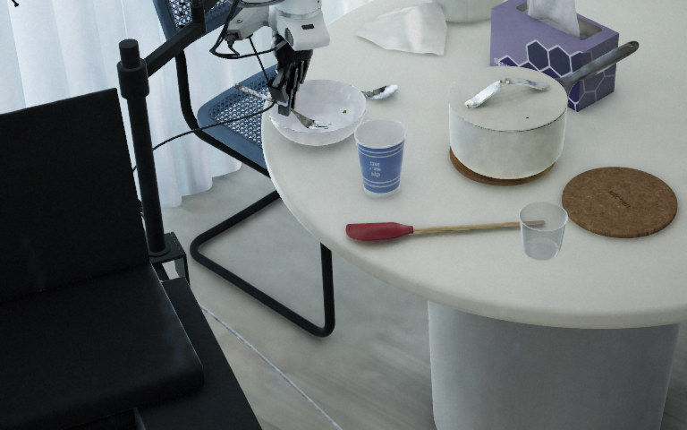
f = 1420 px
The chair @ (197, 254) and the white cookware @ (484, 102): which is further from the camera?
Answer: chair
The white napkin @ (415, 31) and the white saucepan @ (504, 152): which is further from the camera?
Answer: white napkin
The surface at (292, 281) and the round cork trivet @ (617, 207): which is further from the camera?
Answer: surface at (292, 281)
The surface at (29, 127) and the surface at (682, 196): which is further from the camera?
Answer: surface at (682, 196)
